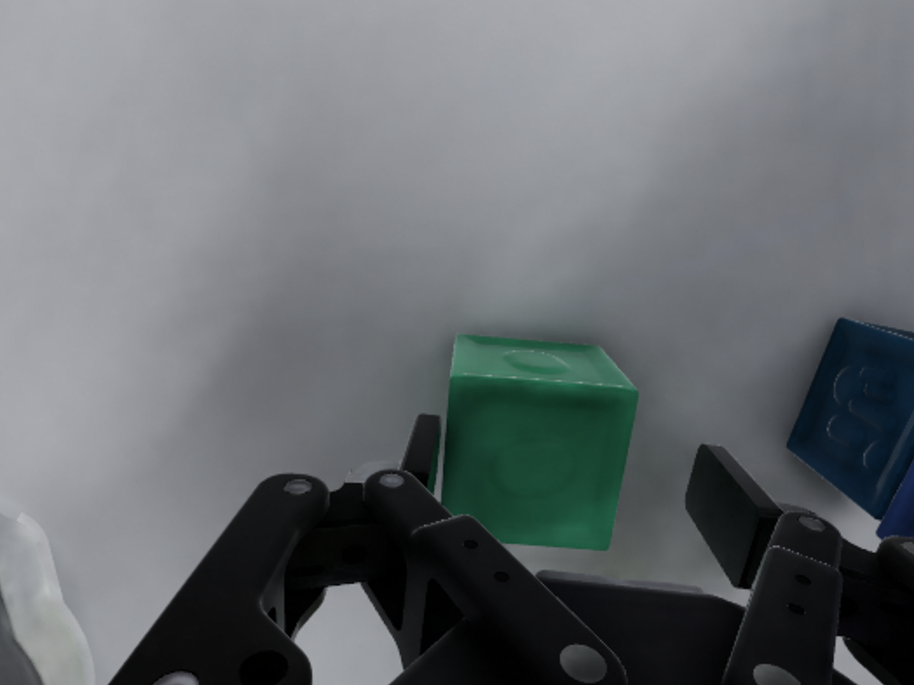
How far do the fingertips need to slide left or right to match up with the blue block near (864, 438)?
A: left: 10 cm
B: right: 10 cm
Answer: B: right: 10 cm
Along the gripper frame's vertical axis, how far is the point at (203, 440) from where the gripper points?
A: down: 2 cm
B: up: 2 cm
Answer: A: down: 2 cm
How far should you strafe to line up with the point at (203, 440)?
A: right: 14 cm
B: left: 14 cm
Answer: B: left: 14 cm
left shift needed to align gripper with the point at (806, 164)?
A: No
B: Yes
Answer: A: No
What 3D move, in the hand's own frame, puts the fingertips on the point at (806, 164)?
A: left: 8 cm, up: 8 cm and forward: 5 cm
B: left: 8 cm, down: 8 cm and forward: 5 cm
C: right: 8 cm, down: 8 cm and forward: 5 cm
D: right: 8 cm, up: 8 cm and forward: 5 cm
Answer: D: right: 8 cm, up: 8 cm and forward: 5 cm
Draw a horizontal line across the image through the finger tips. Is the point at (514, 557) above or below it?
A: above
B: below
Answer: B: below
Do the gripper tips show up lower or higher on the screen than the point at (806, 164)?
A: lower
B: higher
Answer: A: lower
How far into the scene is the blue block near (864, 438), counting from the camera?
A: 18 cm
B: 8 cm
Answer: A: 18 cm
